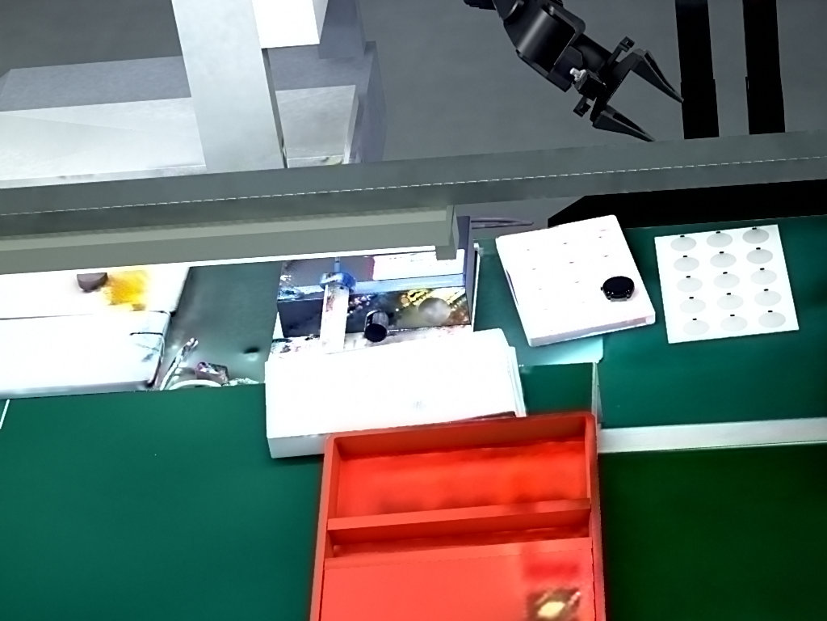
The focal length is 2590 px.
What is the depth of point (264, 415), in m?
2.986
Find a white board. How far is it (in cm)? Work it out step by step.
Pixel: (582, 259)
Edge pixels: (512, 292), (636, 268)
Apparent size = √((636 − 512)² + (292 − 268)²) = 126 px
Actual size ≈ 16.0 cm
Distance = focal length × actual size ÷ apparent size = 2590 × 16.0 ÷ 126 = 328.9 cm
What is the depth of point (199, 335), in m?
3.286
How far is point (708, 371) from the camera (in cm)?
308.7
